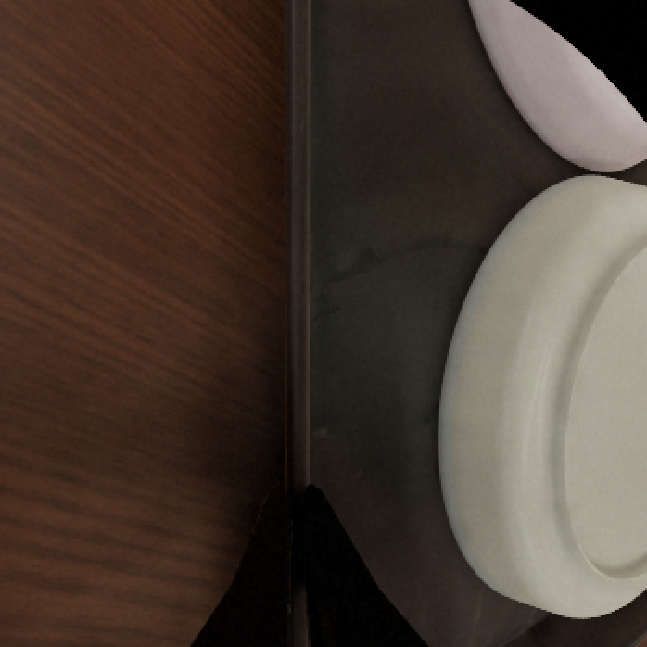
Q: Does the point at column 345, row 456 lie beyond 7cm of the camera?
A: yep
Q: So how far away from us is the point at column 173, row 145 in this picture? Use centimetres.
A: roughly 8cm
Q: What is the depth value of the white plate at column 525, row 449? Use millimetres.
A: roughly 128mm
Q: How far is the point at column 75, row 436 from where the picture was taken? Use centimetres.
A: roughly 8cm
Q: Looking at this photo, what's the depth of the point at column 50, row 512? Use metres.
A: roughly 0.08m
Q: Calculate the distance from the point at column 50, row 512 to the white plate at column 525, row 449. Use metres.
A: roughly 0.13m
